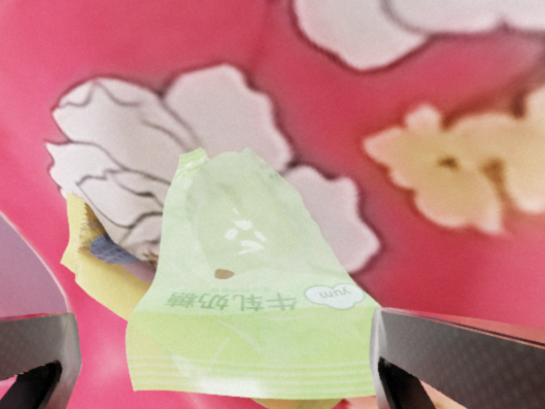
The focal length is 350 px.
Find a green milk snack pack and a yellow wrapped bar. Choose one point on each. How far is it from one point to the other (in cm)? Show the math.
Green milk snack pack: at (301, 329), depth ≈ 9.9 cm
Yellow wrapped bar: at (91, 250), depth ≈ 11.6 cm
Difference in the image plane ≈ 7.1 cm
Depth difference = 11.6 − 9.9 = 1.7 cm
Straight-line distance = √(difference in the image plane² + depth difference²) = √(7.1² + 1.7²) = 7.3 cm
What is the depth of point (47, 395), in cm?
6.4
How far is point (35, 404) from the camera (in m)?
0.063
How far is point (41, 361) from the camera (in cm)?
6.1
